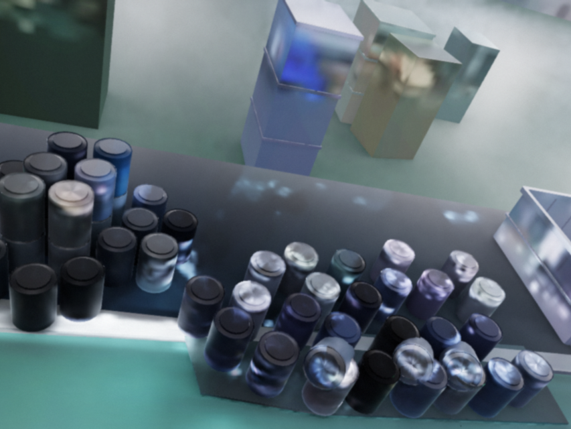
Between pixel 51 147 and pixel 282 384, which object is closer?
pixel 282 384

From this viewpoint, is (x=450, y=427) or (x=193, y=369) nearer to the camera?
(x=193, y=369)

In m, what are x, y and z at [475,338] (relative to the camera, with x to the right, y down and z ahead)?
(0.321, 0.210, 0.863)

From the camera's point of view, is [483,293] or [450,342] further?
[483,293]

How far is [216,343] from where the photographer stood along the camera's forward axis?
721mm

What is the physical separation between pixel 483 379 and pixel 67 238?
65.7cm

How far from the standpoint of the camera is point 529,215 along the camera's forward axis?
1171 mm

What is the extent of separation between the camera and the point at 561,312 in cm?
104.6

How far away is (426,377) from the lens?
0.74 metres

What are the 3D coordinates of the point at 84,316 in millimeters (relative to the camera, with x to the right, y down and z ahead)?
(-296, 149, 740)

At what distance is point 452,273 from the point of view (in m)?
1.01

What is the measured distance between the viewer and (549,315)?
3.530ft

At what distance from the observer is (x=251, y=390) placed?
0.74m

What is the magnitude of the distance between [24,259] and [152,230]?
0.635ft

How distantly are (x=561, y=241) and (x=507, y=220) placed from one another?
18.3 cm

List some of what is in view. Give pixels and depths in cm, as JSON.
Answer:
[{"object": "black cylinder", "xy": [24, 292], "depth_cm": 66.5}]

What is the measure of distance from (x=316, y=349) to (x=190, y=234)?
11.67 inches

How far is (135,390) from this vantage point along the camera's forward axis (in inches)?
27.73
